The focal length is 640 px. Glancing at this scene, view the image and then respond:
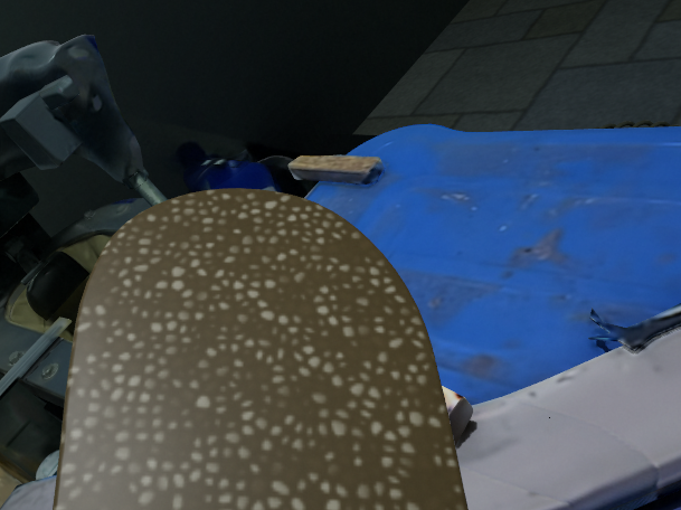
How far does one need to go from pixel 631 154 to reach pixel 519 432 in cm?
14.5

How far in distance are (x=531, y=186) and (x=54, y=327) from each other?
1.540 ft

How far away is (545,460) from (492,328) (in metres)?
0.065

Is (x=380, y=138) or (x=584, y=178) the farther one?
(x=380, y=138)

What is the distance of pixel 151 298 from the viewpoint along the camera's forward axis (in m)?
0.117

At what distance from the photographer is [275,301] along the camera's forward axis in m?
0.120

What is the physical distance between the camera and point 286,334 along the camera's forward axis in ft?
0.376

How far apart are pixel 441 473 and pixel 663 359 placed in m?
0.123

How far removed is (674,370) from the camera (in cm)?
19.2

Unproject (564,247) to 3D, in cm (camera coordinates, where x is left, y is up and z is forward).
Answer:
(-8.4, 0.2, 26.0)

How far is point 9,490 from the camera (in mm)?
582

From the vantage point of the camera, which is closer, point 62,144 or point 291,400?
point 291,400

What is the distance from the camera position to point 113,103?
42.4 centimetres

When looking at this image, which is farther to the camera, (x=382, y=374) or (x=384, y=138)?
(x=384, y=138)

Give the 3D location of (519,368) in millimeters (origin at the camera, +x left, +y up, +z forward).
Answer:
(-59, -39, 225)

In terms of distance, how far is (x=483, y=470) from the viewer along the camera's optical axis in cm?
18.9

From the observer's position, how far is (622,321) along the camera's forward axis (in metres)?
0.224
